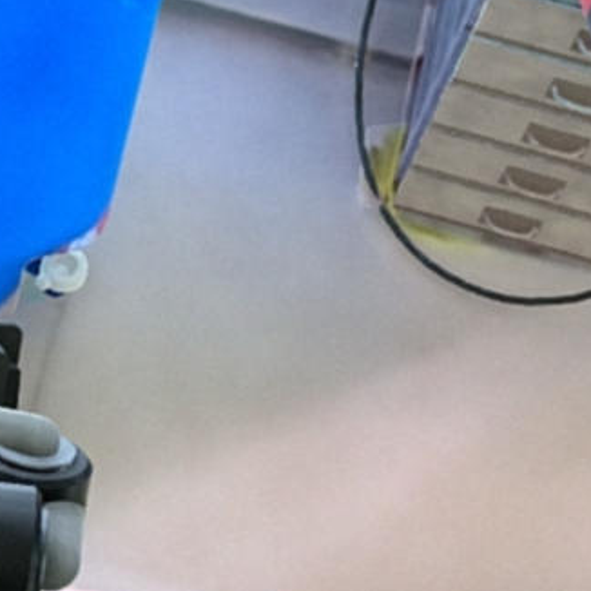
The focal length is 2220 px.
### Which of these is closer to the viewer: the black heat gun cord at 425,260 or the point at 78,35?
point at 78,35

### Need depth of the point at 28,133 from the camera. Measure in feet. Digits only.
4

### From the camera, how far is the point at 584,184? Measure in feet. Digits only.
5

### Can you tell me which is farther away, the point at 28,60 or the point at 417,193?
point at 417,193

